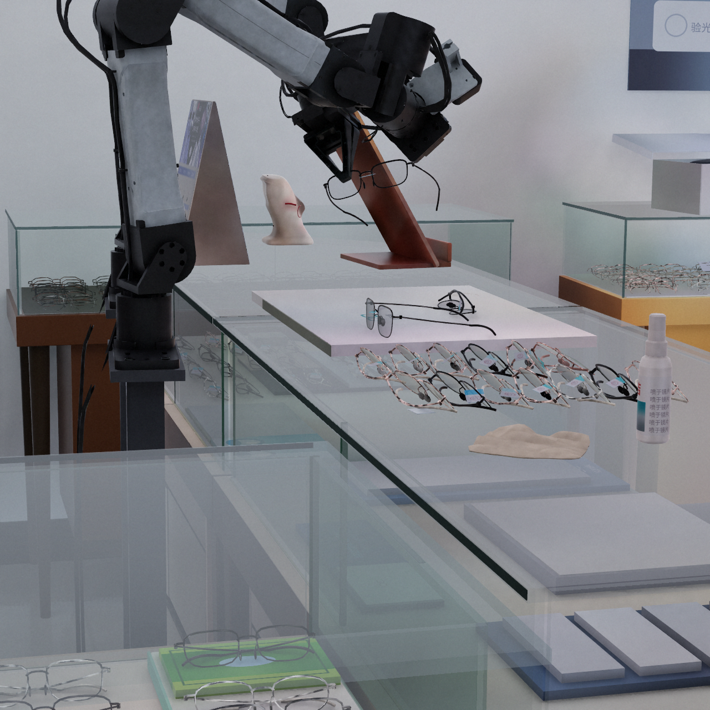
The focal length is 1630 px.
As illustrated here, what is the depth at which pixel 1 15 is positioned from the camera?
155.00 inches

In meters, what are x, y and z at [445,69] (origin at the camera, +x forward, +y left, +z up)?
(1.894, -0.105, 0.333)

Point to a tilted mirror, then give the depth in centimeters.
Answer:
(402, 240), 287.1 centimeters

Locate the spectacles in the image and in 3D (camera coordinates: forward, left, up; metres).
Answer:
(392,178), at (2.219, -0.051, 0.241)

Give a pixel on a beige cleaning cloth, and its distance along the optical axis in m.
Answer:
(497, 445), 1.437 m

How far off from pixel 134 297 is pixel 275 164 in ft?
7.875

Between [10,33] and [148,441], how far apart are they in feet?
7.759

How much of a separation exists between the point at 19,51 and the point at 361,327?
2206 mm

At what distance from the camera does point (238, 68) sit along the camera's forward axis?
13.456 ft

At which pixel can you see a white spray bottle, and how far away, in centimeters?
[654, 411], 146.0 centimeters

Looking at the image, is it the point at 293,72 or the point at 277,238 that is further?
the point at 277,238

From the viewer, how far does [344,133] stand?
2246 millimetres

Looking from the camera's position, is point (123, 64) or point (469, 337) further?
point (469, 337)

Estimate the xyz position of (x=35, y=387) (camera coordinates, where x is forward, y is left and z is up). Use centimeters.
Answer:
(364.3, 71.6, -7.3)

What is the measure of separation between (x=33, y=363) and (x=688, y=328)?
1596 millimetres

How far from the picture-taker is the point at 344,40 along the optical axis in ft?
7.554

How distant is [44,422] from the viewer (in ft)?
12.012

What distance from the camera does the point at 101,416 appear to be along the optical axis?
12.124 ft

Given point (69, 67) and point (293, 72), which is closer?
point (293, 72)

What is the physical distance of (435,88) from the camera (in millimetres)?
1978

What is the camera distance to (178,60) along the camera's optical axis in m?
4.061
